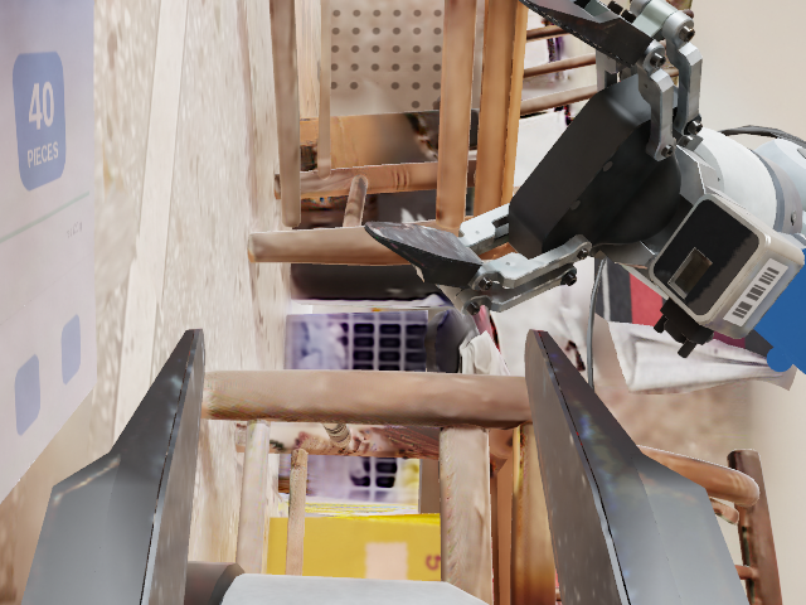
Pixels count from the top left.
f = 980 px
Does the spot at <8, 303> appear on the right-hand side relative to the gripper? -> no
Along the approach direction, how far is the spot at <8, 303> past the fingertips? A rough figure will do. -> ~13cm
